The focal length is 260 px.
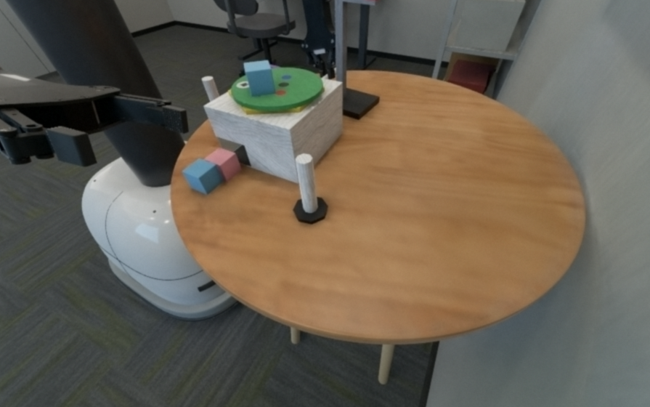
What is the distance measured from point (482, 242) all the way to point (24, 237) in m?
1.939

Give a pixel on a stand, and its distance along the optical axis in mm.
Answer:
(351, 100), 488 mm

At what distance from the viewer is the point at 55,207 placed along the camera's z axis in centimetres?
146.9

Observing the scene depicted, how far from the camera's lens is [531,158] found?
370 millimetres

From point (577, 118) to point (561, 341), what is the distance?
1.262 feet

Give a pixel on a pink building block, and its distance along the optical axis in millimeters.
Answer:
(231, 160), 357 millimeters

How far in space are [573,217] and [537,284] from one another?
0.121m

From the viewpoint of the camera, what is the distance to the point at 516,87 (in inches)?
43.16

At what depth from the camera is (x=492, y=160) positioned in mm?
371

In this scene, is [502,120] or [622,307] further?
[502,120]

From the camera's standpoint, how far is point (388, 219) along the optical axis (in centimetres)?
30.5

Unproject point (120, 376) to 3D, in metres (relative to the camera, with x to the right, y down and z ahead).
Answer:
(-0.675, 0.578, 0.900)

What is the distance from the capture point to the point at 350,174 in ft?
1.195

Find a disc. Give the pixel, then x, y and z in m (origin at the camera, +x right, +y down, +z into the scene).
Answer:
(301, 93), at (-0.028, -0.138, 0.328)

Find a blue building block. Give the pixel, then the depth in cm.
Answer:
[202,178], 33.2 cm

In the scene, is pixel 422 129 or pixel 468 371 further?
pixel 468 371

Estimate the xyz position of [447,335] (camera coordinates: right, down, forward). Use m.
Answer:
(0.107, 0.115, 0.217)

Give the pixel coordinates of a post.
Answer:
[311,207]

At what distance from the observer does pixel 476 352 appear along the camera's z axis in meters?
0.513

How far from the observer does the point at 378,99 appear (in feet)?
1.617

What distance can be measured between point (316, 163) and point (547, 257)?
0.301 metres

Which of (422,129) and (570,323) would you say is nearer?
(570,323)
